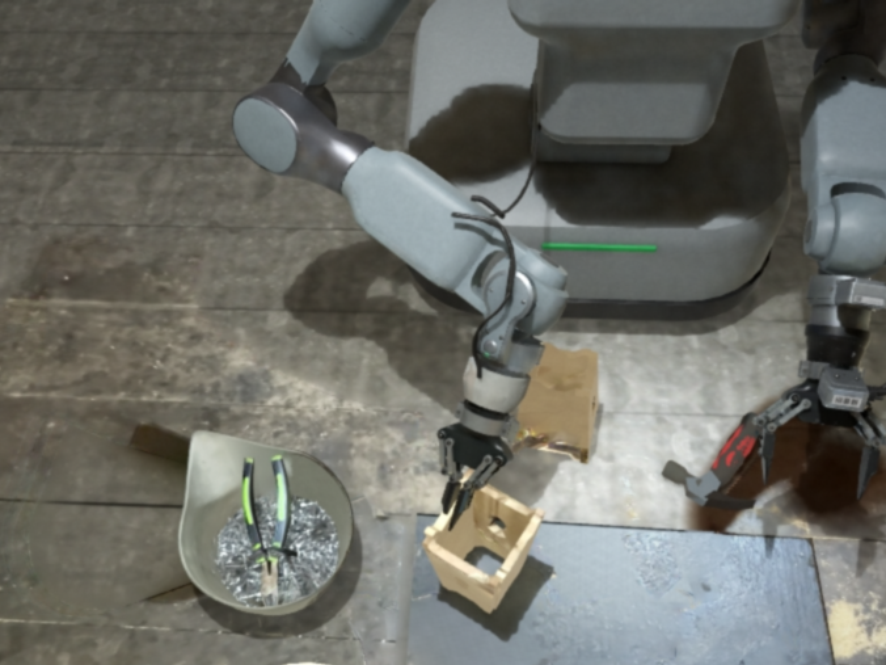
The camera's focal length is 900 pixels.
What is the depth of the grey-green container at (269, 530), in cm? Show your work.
Physical size ≈ 22.8 cm
Edge pixels: (182, 511), (350, 548)
Size in pixels = sqrt((350 - 182)^2 + (548 - 511)^2) = 172 px
Depth = focal length * physical size / size in pixels = 900 * 22.8 / 172 = 119.3 cm
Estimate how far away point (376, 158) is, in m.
1.04
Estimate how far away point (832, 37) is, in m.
1.13
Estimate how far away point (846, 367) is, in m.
1.00
